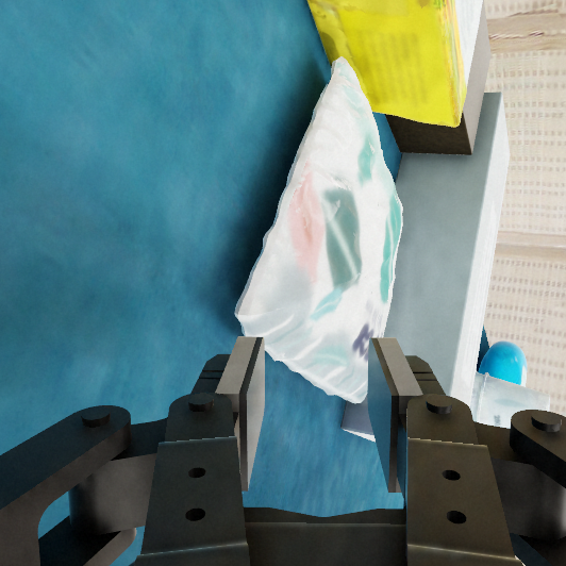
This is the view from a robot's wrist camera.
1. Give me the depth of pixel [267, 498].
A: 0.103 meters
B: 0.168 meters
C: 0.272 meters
C
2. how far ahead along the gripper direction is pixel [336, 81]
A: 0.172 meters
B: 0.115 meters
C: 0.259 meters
B
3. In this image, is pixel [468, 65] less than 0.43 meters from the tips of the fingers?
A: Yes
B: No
A
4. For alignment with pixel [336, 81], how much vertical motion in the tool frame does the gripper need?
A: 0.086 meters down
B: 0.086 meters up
B
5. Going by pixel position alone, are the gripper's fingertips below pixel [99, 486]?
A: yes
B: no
B
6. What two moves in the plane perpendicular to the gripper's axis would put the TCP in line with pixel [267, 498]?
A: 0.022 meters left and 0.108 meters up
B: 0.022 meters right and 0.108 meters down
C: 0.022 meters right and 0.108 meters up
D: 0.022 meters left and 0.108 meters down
D
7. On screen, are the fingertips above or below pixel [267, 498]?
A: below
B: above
B
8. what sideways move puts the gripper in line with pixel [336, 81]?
0.010 meters right
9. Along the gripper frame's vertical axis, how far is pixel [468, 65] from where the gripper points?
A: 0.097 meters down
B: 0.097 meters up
B
